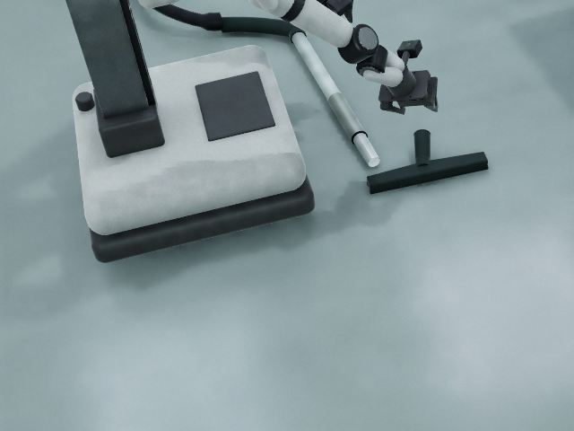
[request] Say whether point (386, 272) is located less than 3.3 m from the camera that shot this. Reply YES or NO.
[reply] YES
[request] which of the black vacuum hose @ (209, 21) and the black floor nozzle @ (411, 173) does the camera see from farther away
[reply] the black vacuum hose
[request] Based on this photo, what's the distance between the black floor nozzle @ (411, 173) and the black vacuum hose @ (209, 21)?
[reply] around 0.81 m
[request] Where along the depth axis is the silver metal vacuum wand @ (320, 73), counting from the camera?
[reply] around 2.64 m
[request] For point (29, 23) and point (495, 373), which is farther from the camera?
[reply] point (29, 23)
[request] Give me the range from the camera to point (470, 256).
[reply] around 2.21 m
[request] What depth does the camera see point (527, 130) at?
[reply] around 2.45 m
